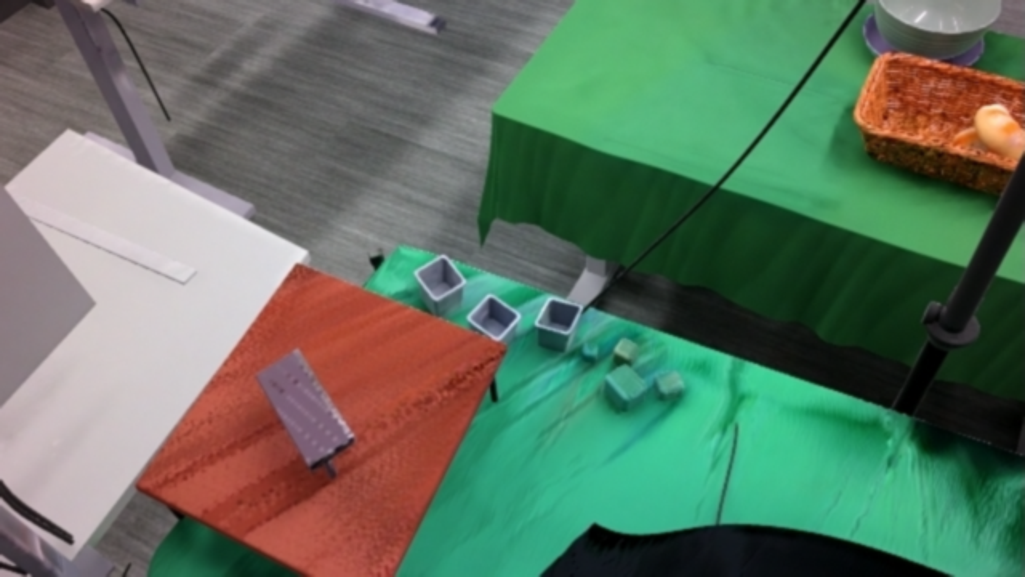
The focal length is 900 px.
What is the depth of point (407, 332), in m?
1.026
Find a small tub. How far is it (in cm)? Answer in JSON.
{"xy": [447, 281], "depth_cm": 116.3}
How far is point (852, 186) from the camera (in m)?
1.384
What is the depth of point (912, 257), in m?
1.307
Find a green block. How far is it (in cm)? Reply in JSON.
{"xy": [619, 383], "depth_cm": 102.8}
